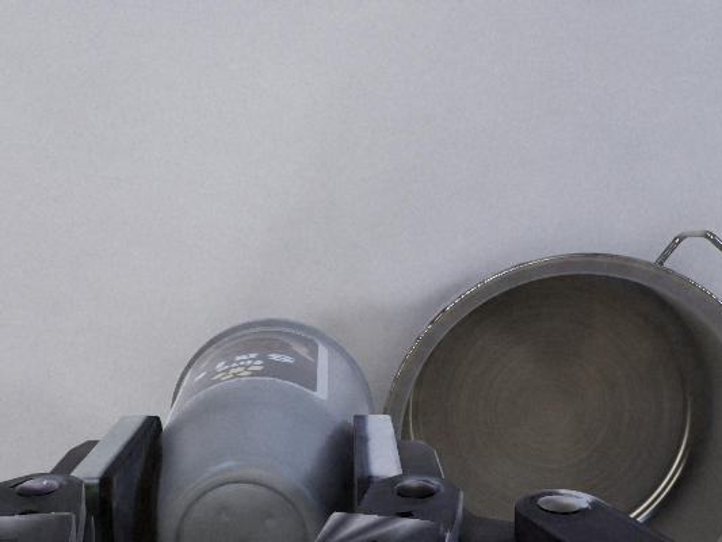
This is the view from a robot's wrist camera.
Query: Quick check: how far is the surface at (566,496) from the surface at (187,171), in cm? Don't use digits.
Result: seventeen centimetres
Query: Kindly provide the distance between the surface at (264,470) and the surface at (111,35). Give it in cm. Don't use digits.
Result: sixteen centimetres
Query: So how far away from us is the surface at (149,38) in this picture, in cm? Don't use digits.
Result: twenty-six centimetres
Query: Give me the range from the camera to the surface at (187,171). Give it in cm. Don't use digits.
Result: twenty-seven centimetres
Query: The surface at (149,38) is how far from the surface at (459,122), in cm? Don't use digits.
Result: nine centimetres
Query: Could you estimate how far the surface at (449,235) is from the camera, in cm? Don't use digits.
Result: twenty-seven centimetres
Query: How much more distant than the surface at (566,496) is the surface at (459,122), in cm? Don't use digits.
Result: fourteen centimetres
Query: Is the surface at (264,470) at less than 10 centimetres from the camera? (Y/N)
Result: N
